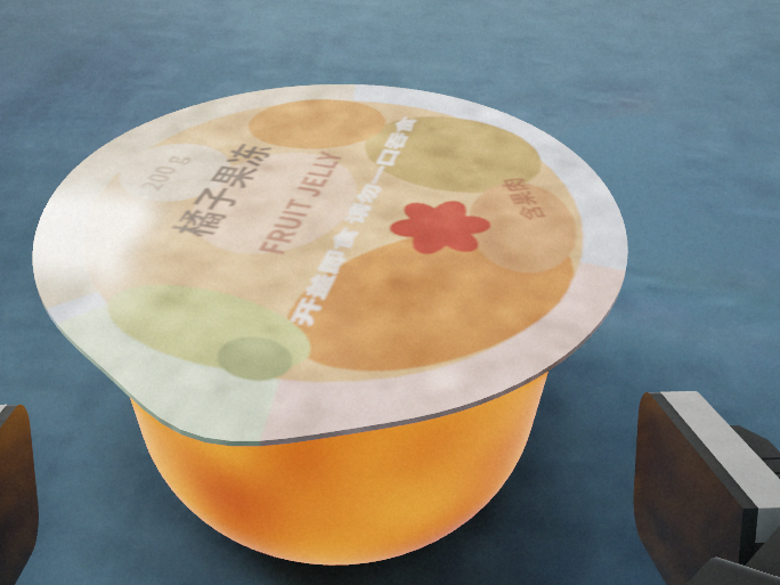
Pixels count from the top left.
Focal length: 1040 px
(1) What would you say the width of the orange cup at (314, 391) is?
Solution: 8.4 cm
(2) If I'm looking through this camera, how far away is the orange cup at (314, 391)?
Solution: 12.9 cm
